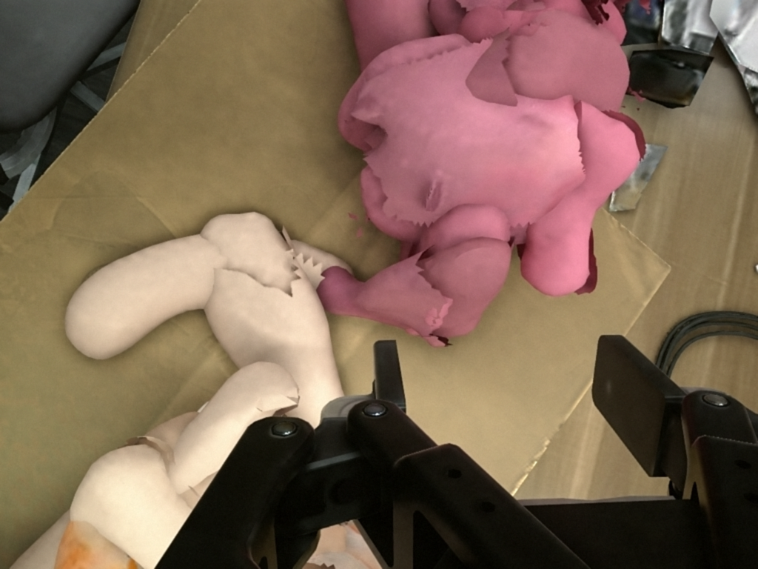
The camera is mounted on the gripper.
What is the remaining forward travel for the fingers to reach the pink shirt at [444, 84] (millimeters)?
Roughly 137 millimeters.
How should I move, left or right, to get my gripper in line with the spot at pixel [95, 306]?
Hmm, left.
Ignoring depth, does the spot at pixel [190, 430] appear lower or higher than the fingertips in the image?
The spot at pixel [190, 430] is lower in the image.
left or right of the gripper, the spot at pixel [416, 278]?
It's left for the spot at pixel [416, 278].
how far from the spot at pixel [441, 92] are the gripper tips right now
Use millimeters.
The fingertips are 155 millimeters from the spot at pixel [441, 92].
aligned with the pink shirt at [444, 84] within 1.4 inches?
no
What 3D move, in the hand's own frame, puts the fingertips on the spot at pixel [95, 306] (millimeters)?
In the end effector's own frame, reaching the spot at pixel [95, 306] takes a move of 180 millimeters to the left, 33 millimeters down and 141 millimeters forward.
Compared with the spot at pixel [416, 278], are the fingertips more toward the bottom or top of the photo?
The fingertips are nearer the bottom of the photo than the spot at pixel [416, 278].
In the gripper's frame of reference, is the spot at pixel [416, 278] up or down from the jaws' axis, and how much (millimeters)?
In the gripper's own frame, the vertical correction needed to align with the spot at pixel [416, 278] is 10 millimeters down.
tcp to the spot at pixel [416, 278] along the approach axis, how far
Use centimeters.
That'd be 11 centimeters.
